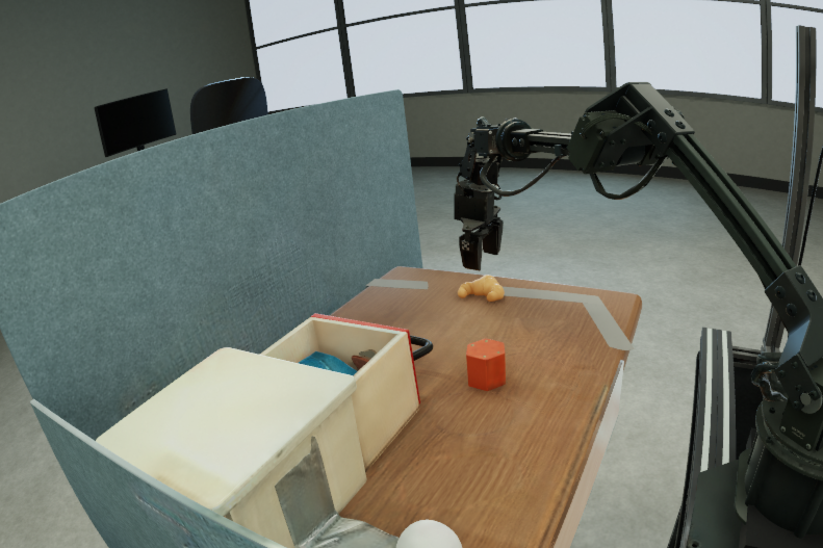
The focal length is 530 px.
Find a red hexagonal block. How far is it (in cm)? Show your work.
Location: (482, 367)
Endpoints: (485, 338), (485, 390)
Size in pixels = 390 - 338 = 52 px
Actual size ≈ 5.5 cm
Depth = focal length × actual size / size in pixels = 530 × 5.5 / 52 = 56.1 cm
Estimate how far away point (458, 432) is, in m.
0.490
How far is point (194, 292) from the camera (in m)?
0.533
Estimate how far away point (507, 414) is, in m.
0.504
